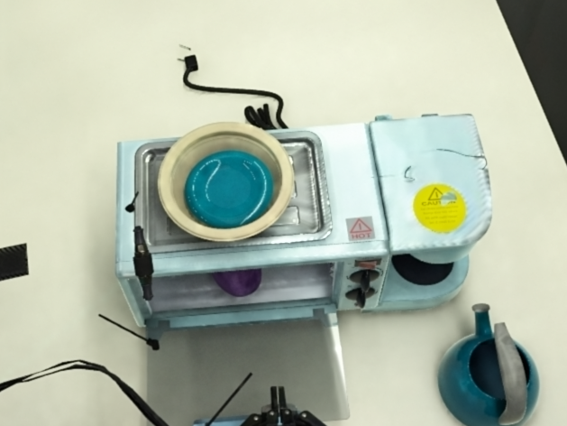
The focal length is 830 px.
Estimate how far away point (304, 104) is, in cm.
130.4
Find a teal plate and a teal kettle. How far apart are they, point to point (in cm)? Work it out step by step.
Teal plate: pixel (214, 185), depth ≈ 99.1 cm
Teal kettle: pixel (491, 384), depth ≈ 105.9 cm
Offset in the image plane ≈ 43.6 cm
Depth offset = 105.9 - 99.1 = 6.8 cm
Distance = √(offset in the image plane² + depth offset²) = √(43.6² + 6.8²) = 44.1 cm
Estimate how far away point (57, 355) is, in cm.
109.6
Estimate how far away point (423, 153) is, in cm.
100.8
